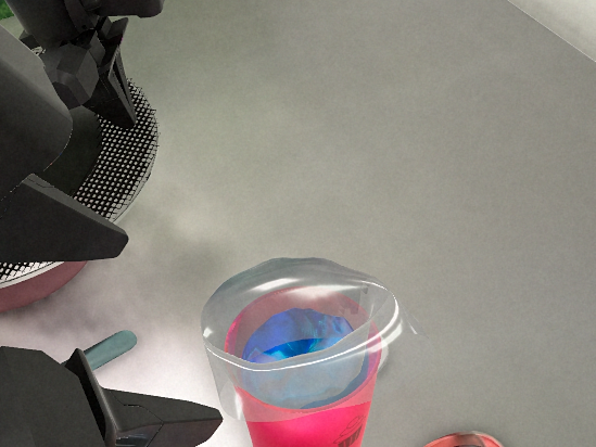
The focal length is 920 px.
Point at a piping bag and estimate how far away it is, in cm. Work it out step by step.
Location: (256, 317)
Edge pixels: (207, 355), (409, 311)
Apparent size = √((409 − 207)² + (355 − 311)²) = 207 px
True size ≈ 10.5 cm
Distance = focal length × true size ÷ apparent size = 920 × 10.5 ÷ 207 = 46.7 cm
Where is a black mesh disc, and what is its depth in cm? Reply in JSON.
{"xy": [84, 164], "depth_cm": 68.5}
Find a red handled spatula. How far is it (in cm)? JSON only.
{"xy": [125, 343], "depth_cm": 67.9}
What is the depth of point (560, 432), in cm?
60.5
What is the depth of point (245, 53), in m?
0.95
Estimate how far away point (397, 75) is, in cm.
90.9
